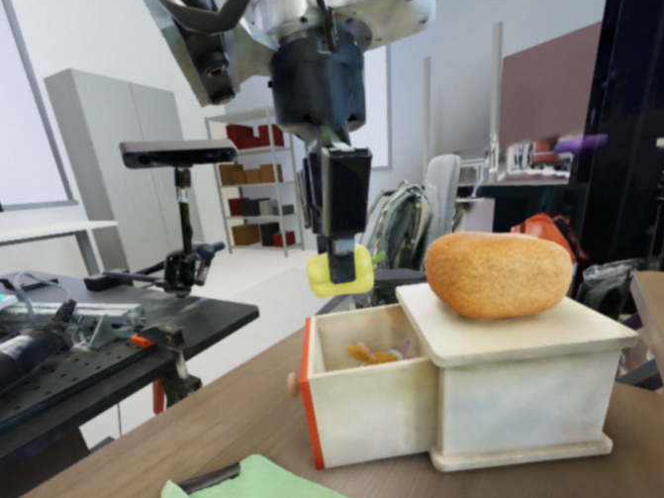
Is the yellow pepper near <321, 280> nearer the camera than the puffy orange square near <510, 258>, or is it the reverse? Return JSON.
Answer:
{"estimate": "puffy orange square"}
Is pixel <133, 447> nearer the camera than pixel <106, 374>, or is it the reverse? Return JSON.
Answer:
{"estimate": "pixel <133, 447>"}
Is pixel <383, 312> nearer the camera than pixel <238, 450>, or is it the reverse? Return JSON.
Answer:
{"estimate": "pixel <238, 450>"}
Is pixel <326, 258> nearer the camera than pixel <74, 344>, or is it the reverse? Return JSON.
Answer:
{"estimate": "pixel <326, 258>"}
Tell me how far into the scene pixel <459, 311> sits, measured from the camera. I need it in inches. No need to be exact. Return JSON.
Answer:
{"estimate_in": 10}
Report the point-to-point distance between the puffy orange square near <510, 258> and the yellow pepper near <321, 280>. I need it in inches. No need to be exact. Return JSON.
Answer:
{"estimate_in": 6}
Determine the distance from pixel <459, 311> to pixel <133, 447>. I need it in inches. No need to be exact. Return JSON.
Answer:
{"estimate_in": 13}
